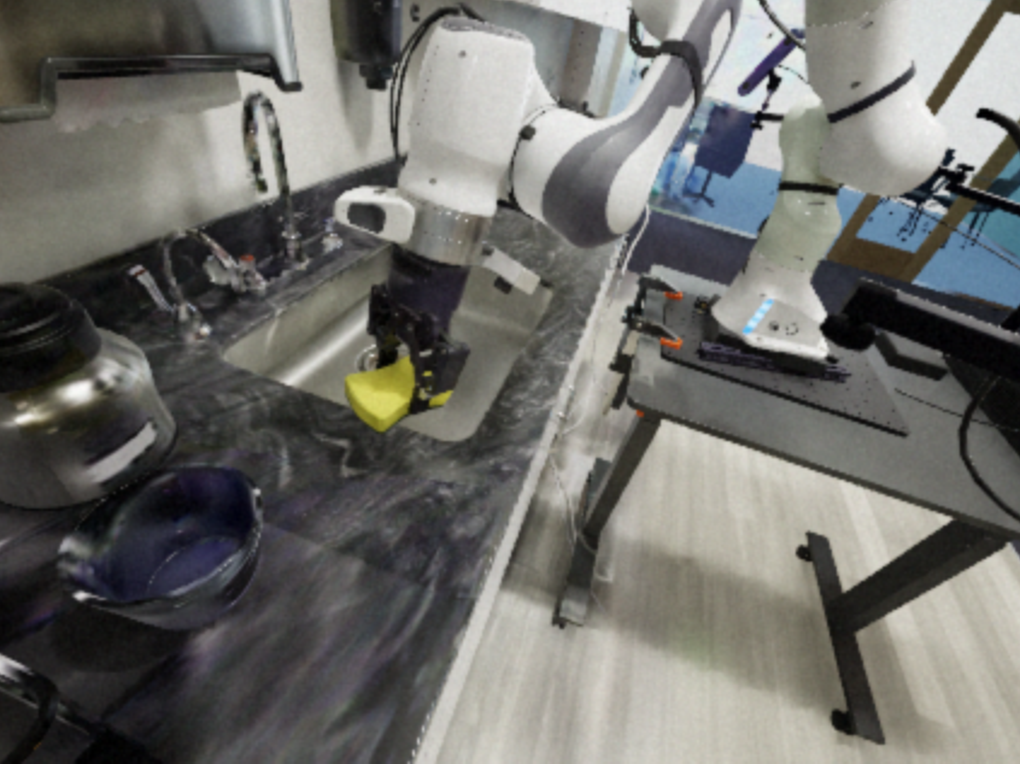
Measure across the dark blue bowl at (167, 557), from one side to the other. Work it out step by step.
Actual size ≈ 12.3 cm
Opposite edges: (159, 469), (159, 626)
Size in the image = 626 - 469 = 157 px
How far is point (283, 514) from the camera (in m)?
0.458
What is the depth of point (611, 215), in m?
0.363
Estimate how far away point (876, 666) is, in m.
1.329
